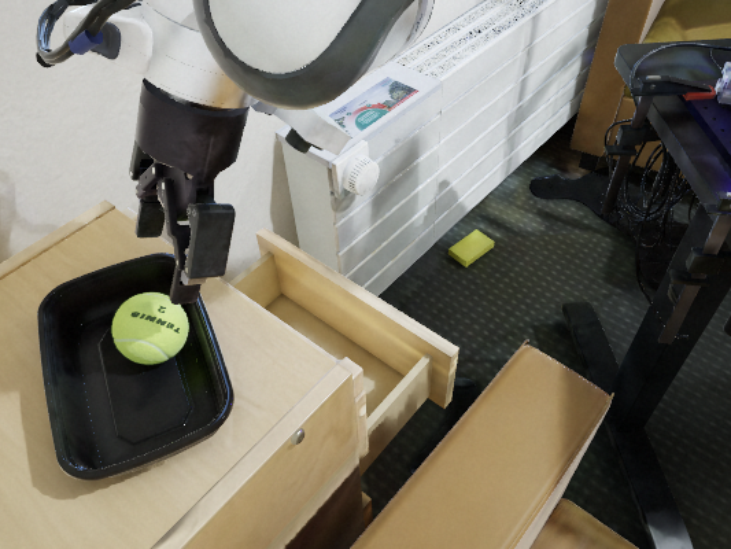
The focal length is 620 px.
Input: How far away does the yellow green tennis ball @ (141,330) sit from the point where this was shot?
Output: It's 54.9 cm away.
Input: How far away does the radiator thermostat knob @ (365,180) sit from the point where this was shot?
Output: It's 102.1 cm away.
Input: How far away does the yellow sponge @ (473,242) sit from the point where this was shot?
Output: It's 167.9 cm away.
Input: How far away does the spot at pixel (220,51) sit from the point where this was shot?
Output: It's 30.0 cm away.
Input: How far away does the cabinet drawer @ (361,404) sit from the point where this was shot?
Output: It's 65.1 cm away.
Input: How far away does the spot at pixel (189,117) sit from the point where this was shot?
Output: It's 42.5 cm away.
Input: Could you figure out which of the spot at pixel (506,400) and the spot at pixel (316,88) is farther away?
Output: Probably the spot at pixel (506,400).
